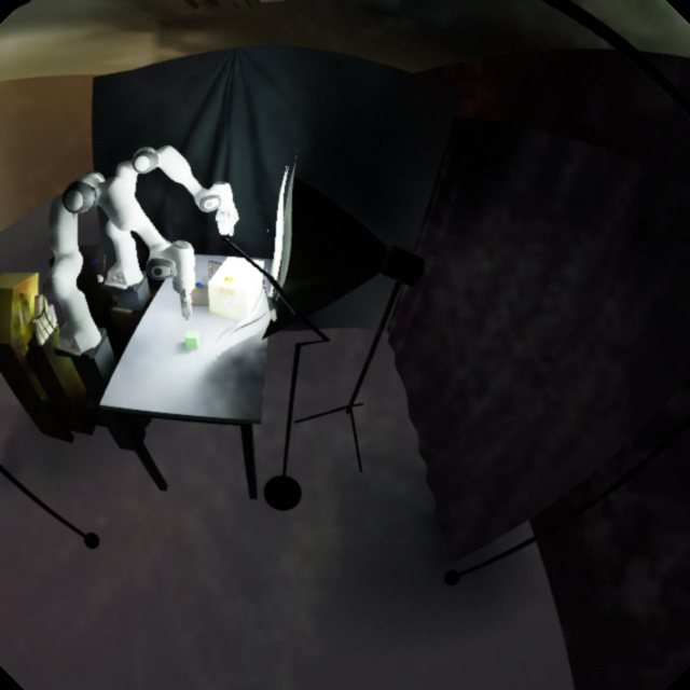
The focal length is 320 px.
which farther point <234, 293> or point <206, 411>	Point <234, 293>
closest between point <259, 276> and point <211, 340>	Point <211, 340>
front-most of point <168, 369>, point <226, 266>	Point <168, 369>
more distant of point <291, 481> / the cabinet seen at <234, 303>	Point <291, 481>
